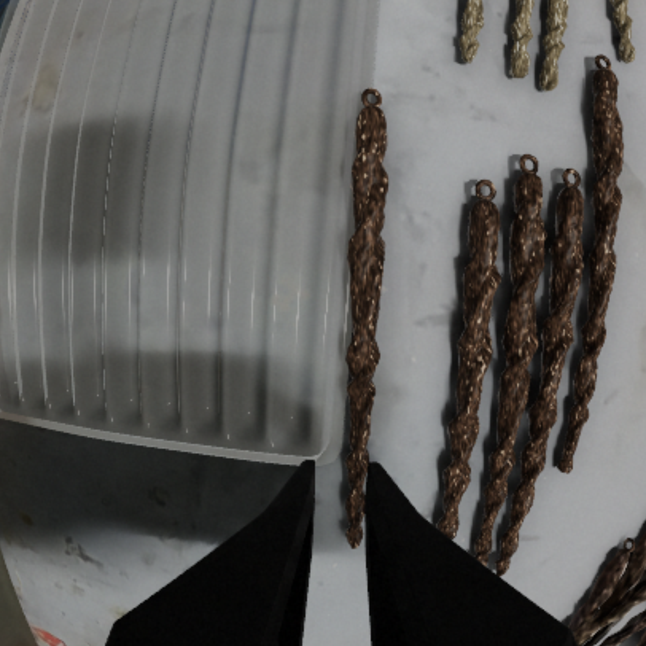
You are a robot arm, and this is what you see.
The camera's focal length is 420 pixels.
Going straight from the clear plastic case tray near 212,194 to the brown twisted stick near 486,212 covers 3.2 inches.
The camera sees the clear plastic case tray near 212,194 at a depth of 4.8 inches.
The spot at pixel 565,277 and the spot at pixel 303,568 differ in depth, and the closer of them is the spot at pixel 303,568.
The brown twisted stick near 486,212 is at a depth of 4.6 inches.
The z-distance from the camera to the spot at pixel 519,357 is 4.9 inches.
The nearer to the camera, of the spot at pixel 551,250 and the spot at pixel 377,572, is the spot at pixel 377,572.
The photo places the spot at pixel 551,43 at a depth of 4.4 inches.
